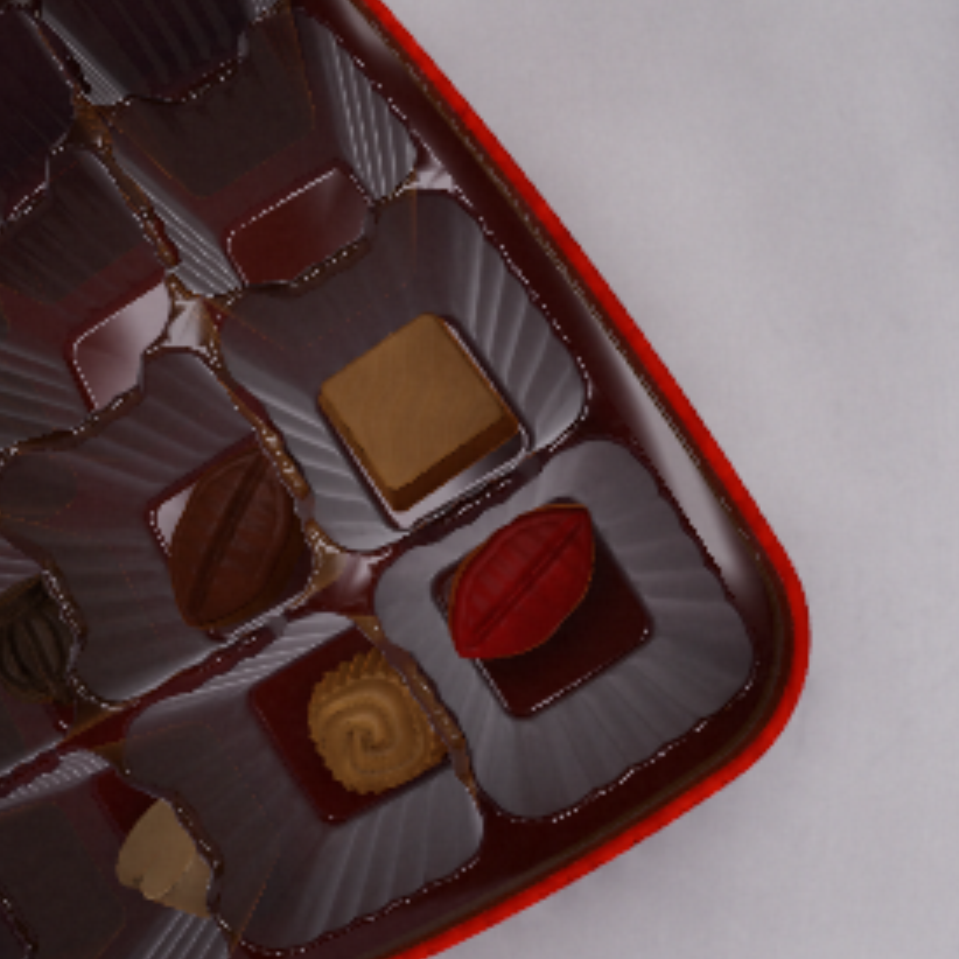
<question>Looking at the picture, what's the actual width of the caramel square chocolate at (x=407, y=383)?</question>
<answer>about 1.1 in</answer>
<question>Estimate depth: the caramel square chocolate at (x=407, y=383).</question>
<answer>about 5.5 in</answer>
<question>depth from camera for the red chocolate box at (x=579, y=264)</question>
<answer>about 3.9 in</answer>
